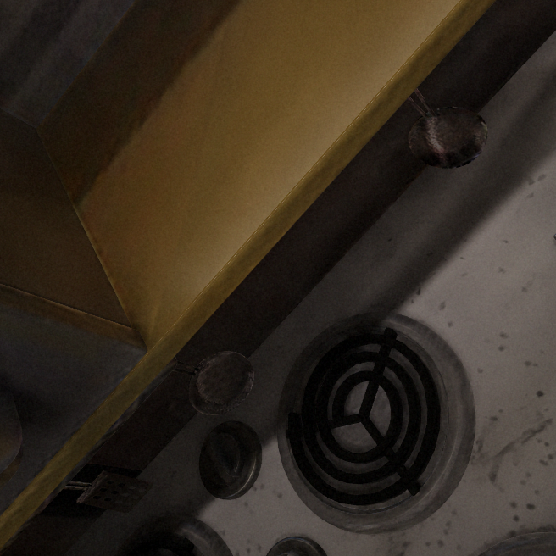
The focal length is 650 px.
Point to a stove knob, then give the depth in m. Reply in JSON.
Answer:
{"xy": [221, 456], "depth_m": 0.450}

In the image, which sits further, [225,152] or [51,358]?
[225,152]

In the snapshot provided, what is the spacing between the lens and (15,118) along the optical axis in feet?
0.857

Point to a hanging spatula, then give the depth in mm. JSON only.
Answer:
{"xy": [97, 484], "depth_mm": 393}

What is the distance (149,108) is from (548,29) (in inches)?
12.15

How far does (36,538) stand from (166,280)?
40.1cm

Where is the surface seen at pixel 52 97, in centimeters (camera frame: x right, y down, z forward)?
(-9.2, -7.3, 26.5)

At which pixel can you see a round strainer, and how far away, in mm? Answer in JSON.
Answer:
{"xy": [234, 380], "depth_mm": 395}

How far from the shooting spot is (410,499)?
1.196 feet

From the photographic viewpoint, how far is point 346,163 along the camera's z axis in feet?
0.566

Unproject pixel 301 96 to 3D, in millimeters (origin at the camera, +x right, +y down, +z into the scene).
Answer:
(6, -50, 180)

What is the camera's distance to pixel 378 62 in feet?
0.546

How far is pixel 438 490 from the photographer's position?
0.359m

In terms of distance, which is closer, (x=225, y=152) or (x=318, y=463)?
(x=225, y=152)

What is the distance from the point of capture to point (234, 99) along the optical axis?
0.645ft

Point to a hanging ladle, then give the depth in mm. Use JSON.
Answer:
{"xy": [454, 137], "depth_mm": 344}

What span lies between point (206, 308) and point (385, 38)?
87 millimetres

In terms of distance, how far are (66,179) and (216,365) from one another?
174 millimetres

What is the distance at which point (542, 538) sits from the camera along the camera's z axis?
32.2cm

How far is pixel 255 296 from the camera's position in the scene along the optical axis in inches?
17.51

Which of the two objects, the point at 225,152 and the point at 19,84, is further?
the point at 19,84
